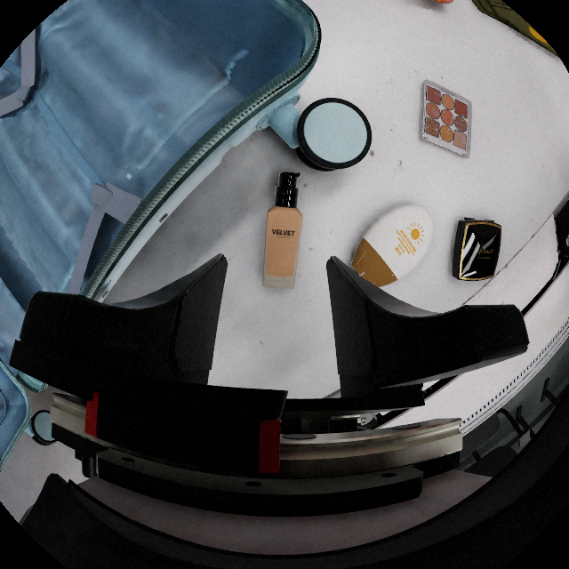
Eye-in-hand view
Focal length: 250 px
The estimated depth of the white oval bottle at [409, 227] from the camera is 20 centimetres.
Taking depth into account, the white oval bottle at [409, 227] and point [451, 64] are 21 centimetres apart.
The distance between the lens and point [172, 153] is 17 centimetres.
